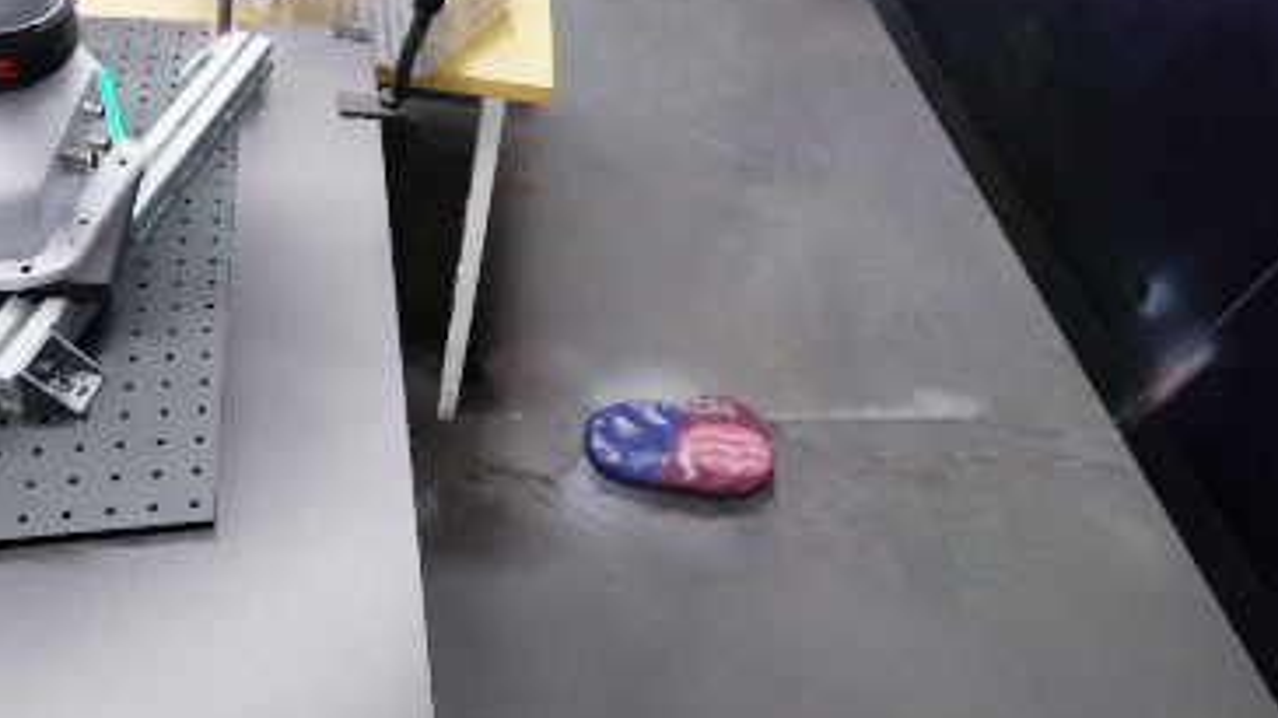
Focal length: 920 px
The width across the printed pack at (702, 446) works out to 0.18 m.
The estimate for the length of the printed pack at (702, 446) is 0.36 m.
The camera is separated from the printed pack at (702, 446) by 1.68 m.
